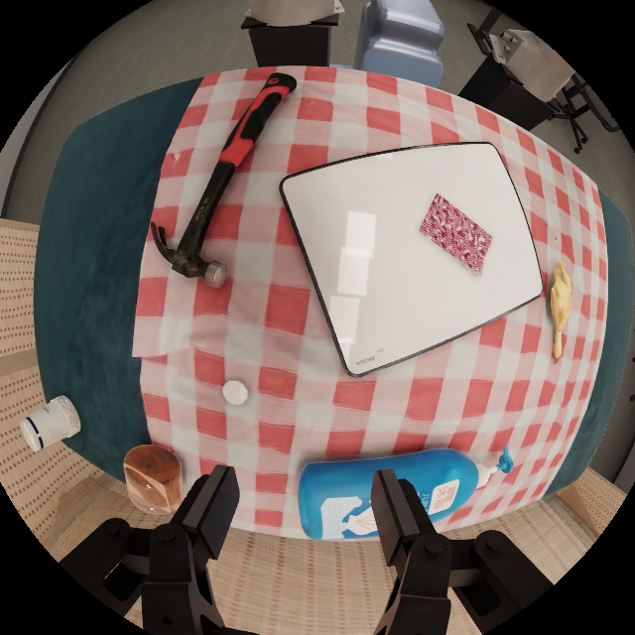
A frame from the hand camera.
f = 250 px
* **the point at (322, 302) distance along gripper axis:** 0.166 m.
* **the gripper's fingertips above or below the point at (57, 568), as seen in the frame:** Above.
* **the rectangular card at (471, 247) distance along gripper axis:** 0.165 m.
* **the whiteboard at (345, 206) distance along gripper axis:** 0.167 m.
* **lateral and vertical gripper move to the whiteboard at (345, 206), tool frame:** Right: 0.035 m, then up: 0.168 m.
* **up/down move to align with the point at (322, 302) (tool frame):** Up: 0.070 m.
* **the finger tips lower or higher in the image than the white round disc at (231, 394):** Lower.
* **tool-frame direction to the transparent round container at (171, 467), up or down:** Down.
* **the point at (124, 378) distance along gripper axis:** 0.171 m.
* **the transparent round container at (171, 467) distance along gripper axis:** 0.138 m.
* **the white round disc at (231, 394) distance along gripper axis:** 0.163 m.
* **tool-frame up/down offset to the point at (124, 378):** Down: 0.030 m.
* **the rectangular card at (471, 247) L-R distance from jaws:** Right: 0.181 m.
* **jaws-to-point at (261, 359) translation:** Left: 0.054 m, then up: 0.009 m, then forward: 0.171 m.
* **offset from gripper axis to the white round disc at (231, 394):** Left: 0.088 m, then down: 0.030 m.
